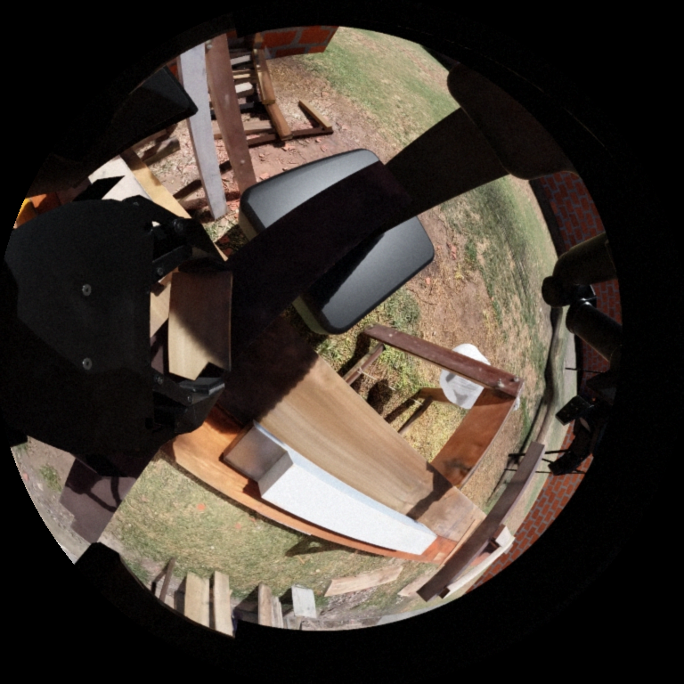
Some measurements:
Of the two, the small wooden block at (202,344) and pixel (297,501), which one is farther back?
Pixel (297,501).
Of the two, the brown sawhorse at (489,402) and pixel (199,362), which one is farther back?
The brown sawhorse at (489,402).
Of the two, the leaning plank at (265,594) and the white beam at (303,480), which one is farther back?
The leaning plank.
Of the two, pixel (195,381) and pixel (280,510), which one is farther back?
Pixel (280,510).
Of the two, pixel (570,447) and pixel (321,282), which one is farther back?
Pixel (321,282).
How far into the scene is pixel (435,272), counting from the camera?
Around 126.3 centimeters.
